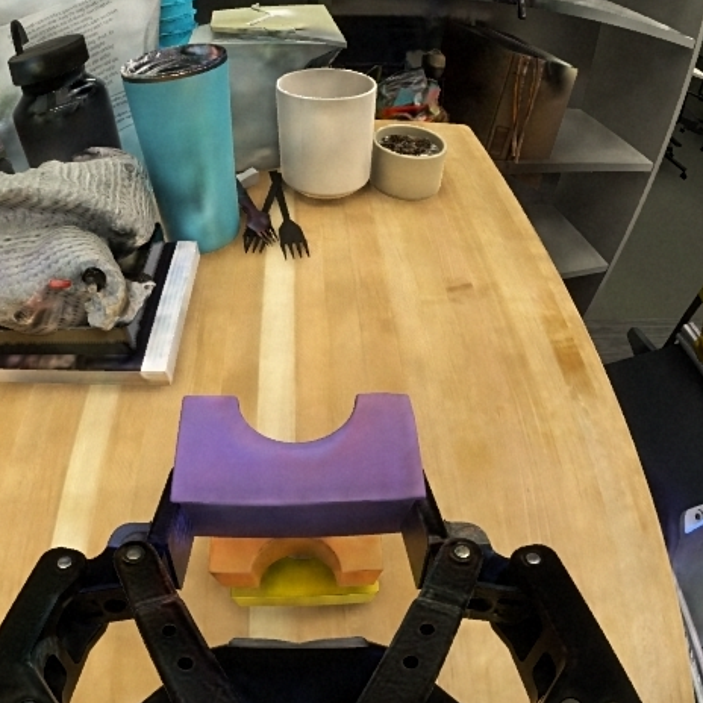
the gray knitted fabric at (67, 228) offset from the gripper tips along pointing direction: 17.8 cm.
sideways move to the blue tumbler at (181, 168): Left 9.4 cm.
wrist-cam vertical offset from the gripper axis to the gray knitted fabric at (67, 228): Up 6.5 cm.
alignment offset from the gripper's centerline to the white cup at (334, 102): Right 3.3 cm / up 15.8 cm.
